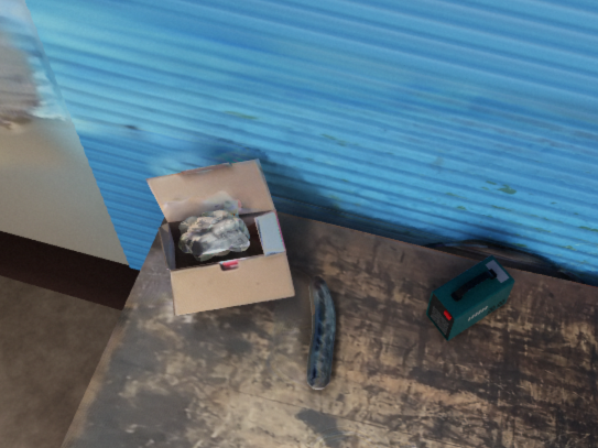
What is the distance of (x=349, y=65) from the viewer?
6.299 ft

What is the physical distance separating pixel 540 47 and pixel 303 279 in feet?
3.32

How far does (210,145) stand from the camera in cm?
241.7

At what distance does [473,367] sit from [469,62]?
0.88m

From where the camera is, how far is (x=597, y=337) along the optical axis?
2.16 m

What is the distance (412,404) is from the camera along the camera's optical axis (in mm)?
2067

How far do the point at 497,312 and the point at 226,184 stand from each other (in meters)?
0.91

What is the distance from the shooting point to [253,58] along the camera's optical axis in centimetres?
201.9

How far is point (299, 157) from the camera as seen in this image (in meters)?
2.32

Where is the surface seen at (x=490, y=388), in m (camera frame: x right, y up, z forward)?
(0.542, -0.463, 2.085)

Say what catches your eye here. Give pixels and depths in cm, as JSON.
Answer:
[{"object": "green welding machine", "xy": [489, 287], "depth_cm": 209.3}, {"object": "dark cylinder", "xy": [321, 363], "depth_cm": 207.6}]

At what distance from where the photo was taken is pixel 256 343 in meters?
2.18

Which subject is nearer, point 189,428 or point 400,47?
point 400,47

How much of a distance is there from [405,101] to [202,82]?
609mm

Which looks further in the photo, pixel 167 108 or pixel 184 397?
pixel 167 108

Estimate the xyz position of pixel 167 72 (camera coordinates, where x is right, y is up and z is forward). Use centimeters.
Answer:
(-37.7, 44.3, 218.4)

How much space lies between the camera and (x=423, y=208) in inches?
91.62
